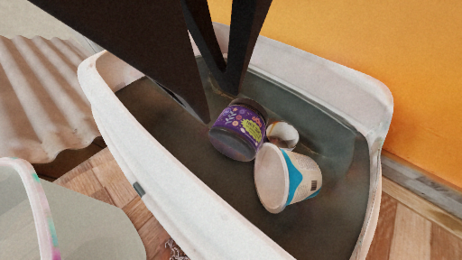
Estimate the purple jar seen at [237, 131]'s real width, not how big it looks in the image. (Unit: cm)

8.5 centimeters

